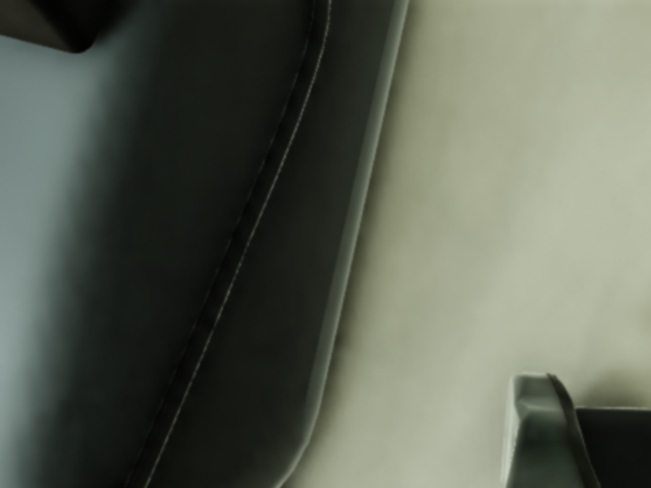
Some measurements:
Pixel (x=353, y=457) is at a depth of 0.149 meters.
Relative to the camera, pixel (x=486, y=67) sits at a depth of 0.164 meters.
The straight-line distance between pixel (x=353, y=457) and pixel (x=486, y=67) is 0.085 meters.
